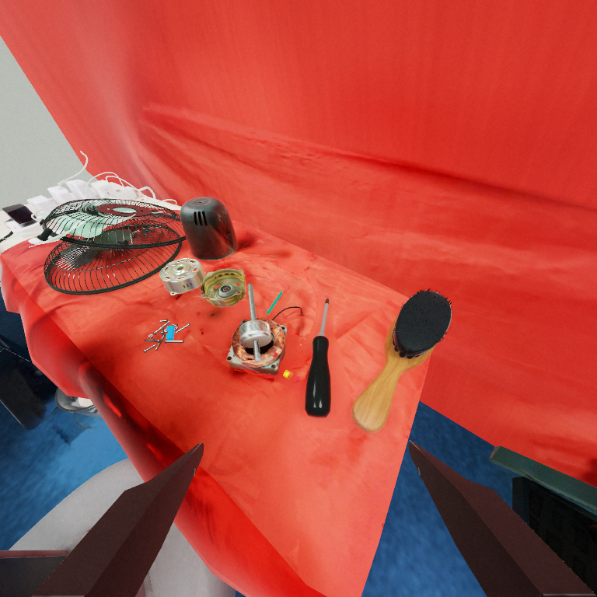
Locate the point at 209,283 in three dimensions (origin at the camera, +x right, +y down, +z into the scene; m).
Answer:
(-0.175, -0.030, 0.418)

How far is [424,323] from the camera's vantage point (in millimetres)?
300

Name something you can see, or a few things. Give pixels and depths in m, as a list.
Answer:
- dark green bar (531, 472): 0.614 m
- black fan grille (155, 270): 0.452 m
- black handled screwdriver (316, 396): 0.251 m
- wooden brush (418, 317): 0.308 m
- metal motor housing (194, 279): 0.413 m
- dark motor cover (206, 233): 0.442 m

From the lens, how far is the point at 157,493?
0.236ft

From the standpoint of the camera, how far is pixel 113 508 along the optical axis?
0.219 feet

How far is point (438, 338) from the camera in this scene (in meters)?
0.285

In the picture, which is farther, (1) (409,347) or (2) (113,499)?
(2) (113,499)

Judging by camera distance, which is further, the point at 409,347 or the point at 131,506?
the point at 409,347

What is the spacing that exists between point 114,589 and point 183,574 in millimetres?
749

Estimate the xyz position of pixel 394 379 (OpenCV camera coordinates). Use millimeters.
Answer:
(126, 107, 280)

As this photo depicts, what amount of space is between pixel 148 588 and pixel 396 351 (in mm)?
762

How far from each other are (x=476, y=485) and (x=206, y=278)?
0.422 metres

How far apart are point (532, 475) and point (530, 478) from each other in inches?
0.65

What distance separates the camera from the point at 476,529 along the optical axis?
66 millimetres

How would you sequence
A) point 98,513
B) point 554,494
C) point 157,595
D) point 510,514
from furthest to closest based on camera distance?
point 554,494, point 98,513, point 157,595, point 510,514

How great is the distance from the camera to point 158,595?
471 millimetres

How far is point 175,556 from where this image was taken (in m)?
0.512

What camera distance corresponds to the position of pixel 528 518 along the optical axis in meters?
0.716
